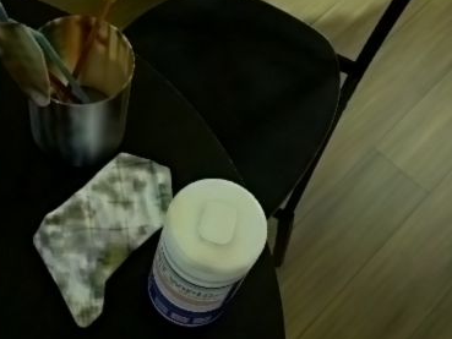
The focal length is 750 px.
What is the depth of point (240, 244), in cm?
77.1
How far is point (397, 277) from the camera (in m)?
1.812
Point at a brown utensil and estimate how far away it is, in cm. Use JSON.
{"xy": [31, 64], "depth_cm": 81.7}
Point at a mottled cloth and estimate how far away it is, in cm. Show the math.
Location: (143, 192)
Edge pixels: (58, 286), (147, 159)
Size in the image = √((147 - 58)² + (286 - 159)²) = 155 px
Actual size ≈ 20.6 cm
Depth = focal length × actual size / size in the image = 750 × 20.6 / 155 = 99.7 cm
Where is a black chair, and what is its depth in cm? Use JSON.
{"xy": [234, 36], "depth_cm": 149.2}
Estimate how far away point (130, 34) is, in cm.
148.9
